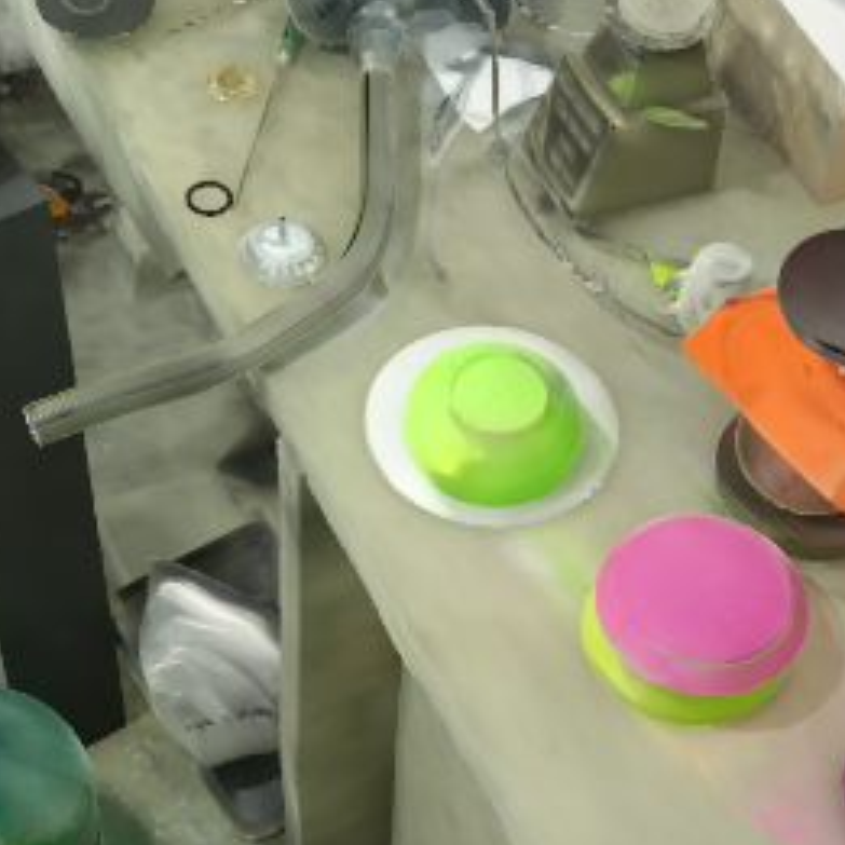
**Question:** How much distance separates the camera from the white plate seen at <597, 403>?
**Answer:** 6 feet

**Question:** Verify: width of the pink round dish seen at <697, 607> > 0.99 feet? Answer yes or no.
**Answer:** no

